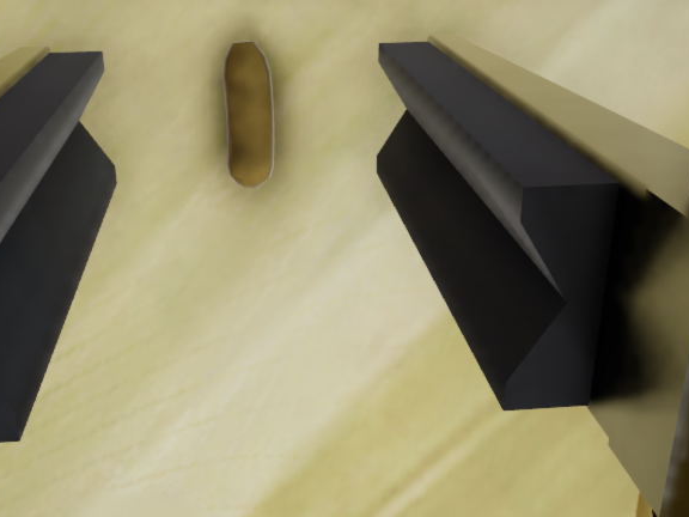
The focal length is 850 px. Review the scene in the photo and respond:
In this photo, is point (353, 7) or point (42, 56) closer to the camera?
point (42, 56)

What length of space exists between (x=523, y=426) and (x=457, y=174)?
0.309ft

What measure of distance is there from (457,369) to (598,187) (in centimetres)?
11.2

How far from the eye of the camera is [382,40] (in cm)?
15.2

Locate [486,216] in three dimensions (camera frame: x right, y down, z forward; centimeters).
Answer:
(1.5, -0.4, 8.9)

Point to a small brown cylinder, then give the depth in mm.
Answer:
(243, 128), 146 mm

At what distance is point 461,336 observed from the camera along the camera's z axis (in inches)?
6.78

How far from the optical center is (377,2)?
0.15m

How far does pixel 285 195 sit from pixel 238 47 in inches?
1.15

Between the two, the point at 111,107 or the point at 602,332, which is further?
the point at 111,107

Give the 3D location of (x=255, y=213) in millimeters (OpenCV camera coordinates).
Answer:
(-17, -8, 159)

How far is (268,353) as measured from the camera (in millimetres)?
168

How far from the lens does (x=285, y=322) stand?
0.17 meters

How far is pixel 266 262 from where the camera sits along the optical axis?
0.533ft

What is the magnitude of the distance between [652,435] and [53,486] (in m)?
0.14

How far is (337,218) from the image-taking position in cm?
16.1

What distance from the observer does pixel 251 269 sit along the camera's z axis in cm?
16.3
